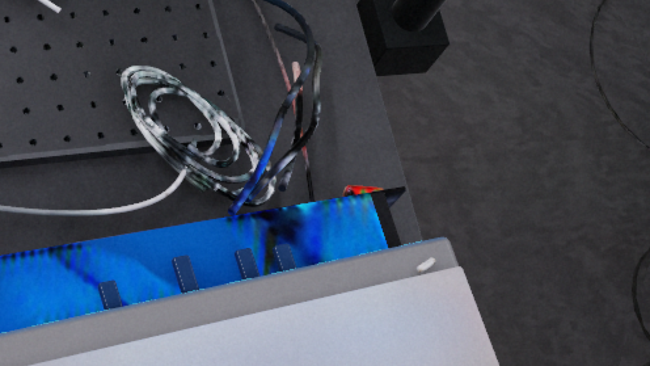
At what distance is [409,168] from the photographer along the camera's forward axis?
2.181m

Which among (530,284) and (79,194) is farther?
(530,284)

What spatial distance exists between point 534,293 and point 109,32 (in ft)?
3.598

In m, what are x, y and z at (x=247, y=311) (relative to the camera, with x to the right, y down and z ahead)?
(-0.051, 0.084, 1.024)

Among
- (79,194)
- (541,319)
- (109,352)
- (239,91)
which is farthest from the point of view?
(541,319)

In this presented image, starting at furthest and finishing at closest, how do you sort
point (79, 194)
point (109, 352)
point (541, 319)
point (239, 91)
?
point (541, 319)
point (239, 91)
point (79, 194)
point (109, 352)

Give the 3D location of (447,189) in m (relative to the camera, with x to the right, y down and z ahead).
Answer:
(0.171, 0.009, 2.189)

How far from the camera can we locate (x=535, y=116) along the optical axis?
229.3cm

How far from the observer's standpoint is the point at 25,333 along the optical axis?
0.969 metres

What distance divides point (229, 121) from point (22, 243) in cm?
18.2

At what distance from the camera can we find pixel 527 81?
7.592 ft

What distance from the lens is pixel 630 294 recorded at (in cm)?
222.2

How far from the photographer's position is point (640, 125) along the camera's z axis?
92.66 inches

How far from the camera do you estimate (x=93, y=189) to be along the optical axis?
1.161 meters

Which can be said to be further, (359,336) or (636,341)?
(636,341)

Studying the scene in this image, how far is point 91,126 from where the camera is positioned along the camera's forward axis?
1.167 m

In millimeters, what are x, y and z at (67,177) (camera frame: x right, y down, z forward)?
(-189, -4, 1158)

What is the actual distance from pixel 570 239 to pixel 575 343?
0.155 meters

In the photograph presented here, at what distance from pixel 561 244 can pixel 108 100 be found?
115.8cm

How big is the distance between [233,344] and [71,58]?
29.6 cm

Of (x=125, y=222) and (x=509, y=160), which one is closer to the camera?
(x=125, y=222)

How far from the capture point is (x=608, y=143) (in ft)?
7.608

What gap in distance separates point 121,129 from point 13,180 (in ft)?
0.292
